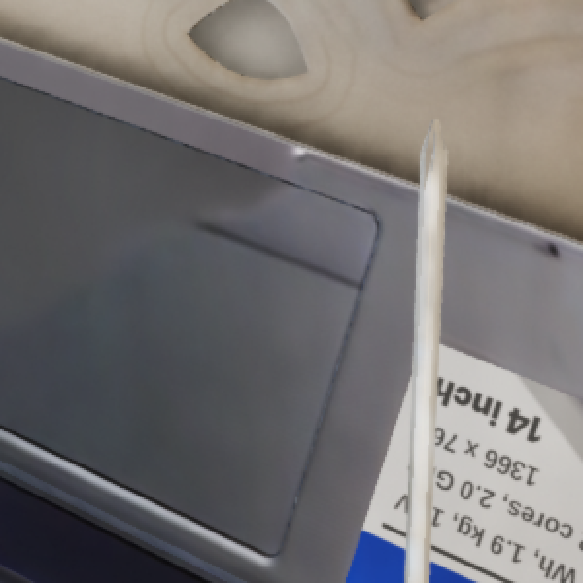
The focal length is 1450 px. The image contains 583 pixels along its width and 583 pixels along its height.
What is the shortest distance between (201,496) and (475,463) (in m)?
0.058

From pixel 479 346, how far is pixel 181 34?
0.092m

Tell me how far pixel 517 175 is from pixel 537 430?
47 millimetres

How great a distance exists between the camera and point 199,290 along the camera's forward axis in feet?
0.929

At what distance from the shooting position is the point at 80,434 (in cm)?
29.7

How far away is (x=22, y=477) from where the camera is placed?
30.5cm

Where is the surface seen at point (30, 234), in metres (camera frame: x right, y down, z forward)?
(-0.054, -0.012, 0.301)

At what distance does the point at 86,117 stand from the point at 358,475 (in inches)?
3.57

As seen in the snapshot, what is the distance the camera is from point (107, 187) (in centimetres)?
29.2

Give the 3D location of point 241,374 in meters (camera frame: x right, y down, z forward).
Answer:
(-0.009, 0.016, 0.280)

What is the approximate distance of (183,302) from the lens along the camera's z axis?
0.285 metres

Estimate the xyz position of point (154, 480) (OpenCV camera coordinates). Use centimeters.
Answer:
(-2.7, 3.8, 29.0)

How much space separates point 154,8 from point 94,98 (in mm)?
23

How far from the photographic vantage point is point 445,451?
0.853 ft

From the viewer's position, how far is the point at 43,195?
0.299 metres

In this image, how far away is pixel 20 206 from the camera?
302 mm

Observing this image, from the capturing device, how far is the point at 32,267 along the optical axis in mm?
301
